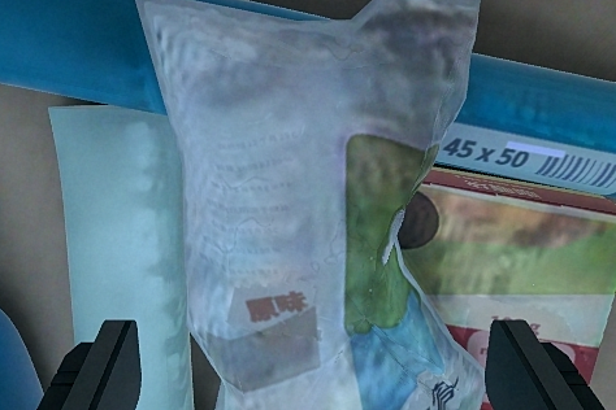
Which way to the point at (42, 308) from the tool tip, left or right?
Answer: left
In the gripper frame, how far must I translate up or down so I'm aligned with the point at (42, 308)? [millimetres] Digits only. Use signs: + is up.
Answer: -59
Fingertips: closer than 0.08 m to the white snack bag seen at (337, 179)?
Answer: yes
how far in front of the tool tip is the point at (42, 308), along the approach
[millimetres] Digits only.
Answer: 105
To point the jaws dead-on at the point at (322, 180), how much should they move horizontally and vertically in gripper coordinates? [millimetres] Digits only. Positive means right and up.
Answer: [5, 25]
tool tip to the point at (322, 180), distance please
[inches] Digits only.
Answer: 2.1
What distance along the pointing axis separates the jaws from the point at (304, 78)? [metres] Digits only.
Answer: 0.056
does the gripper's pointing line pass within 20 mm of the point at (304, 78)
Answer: no
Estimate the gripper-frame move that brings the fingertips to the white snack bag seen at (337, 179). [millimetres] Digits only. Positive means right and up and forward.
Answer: [9, 25, 46]
